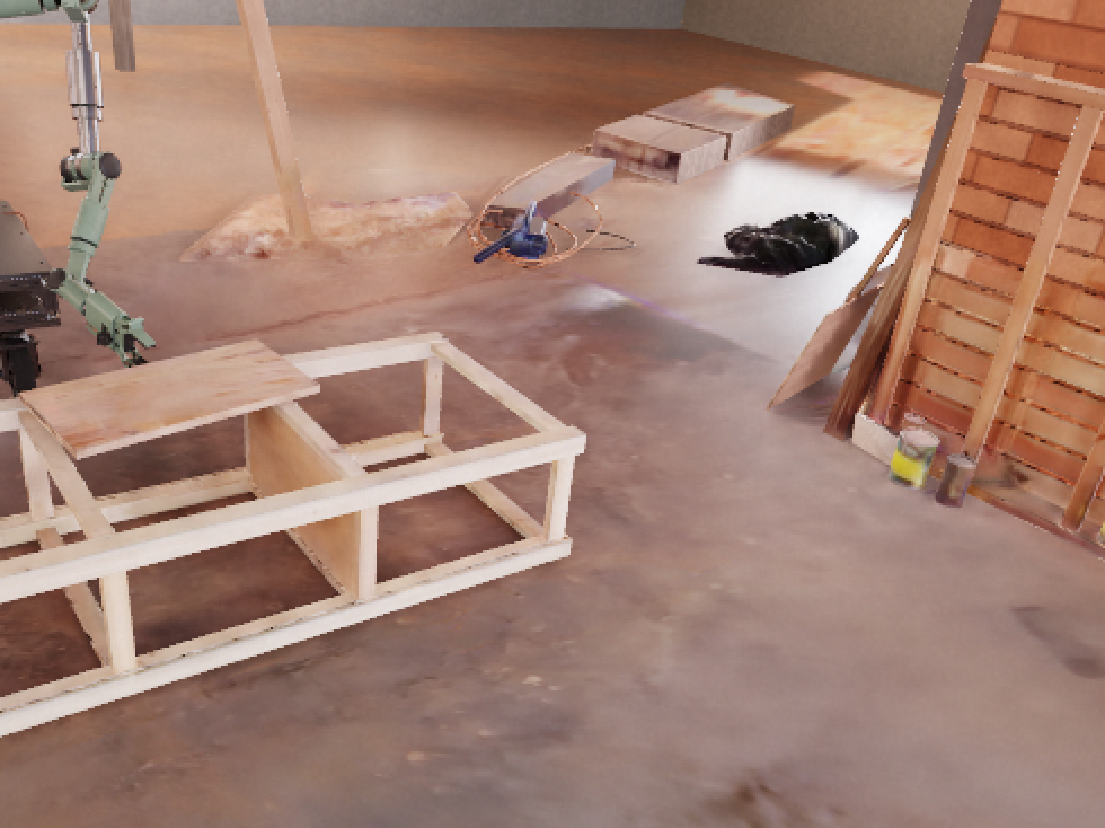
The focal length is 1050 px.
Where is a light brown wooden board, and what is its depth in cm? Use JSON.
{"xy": [215, 384], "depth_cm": 216.7}
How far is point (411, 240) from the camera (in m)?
4.05
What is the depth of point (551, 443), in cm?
214.8
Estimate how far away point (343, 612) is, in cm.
202.5
